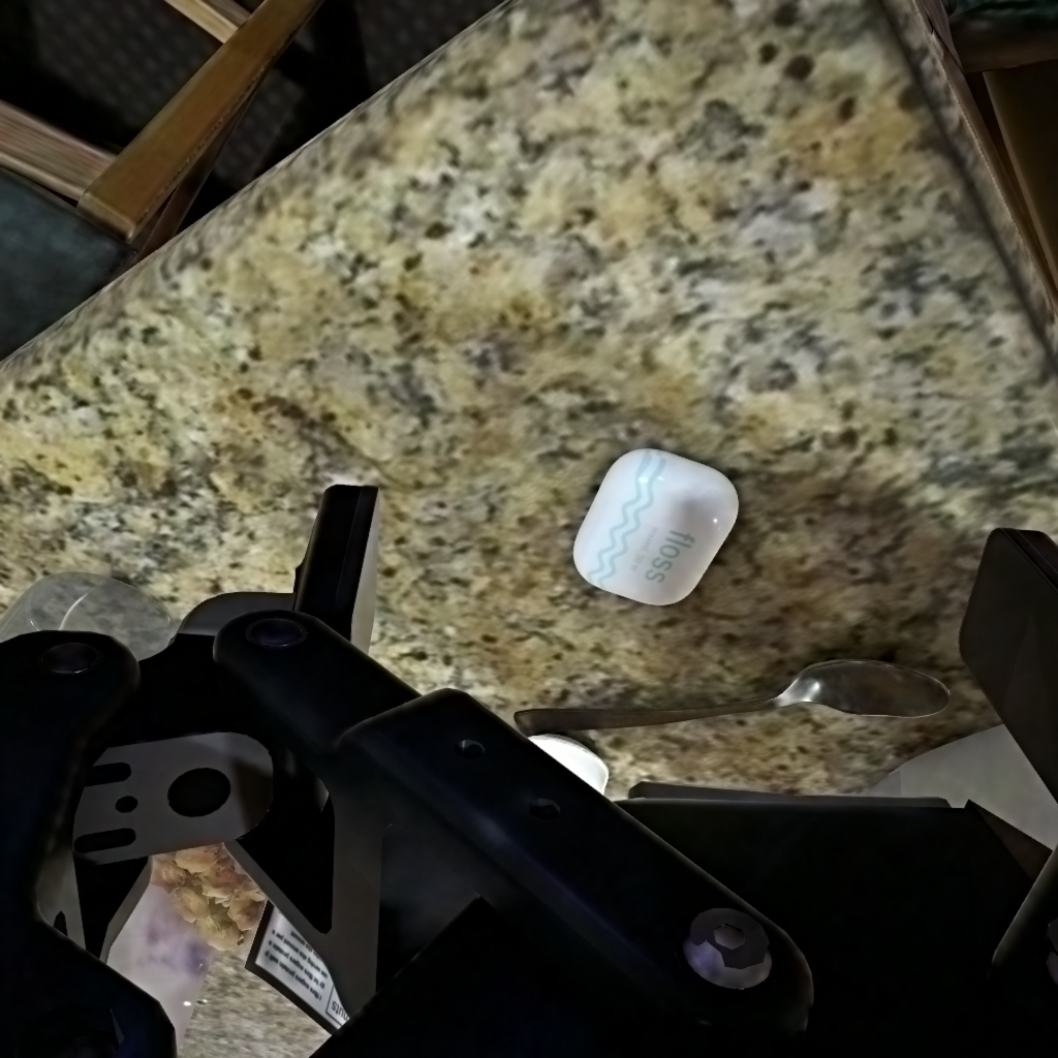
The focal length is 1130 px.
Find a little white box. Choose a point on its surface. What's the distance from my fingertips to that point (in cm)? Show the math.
Where the fingertips would meet: pixel (665, 526), depth ~ 17.4 cm
Little white box: pixel (680, 524), depth ~ 36.0 cm
Forward = object depth - fingertip depth = 36.0 - 17.4 = 18.6 cm
Right of the fingertips ~ 2.7 cm
Down from the fingertips ~ -0.1 cm
Total distance = sqrt(forward**2 + right**2 + down**2) = sqrt(18.6**2 + 2.7**2 + (-0.1)**2) = 18.8 cm
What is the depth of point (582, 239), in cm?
32.1
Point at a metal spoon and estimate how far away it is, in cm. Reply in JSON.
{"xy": [907, 690], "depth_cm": 41.7}
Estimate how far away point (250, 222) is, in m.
0.336
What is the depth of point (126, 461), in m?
0.408
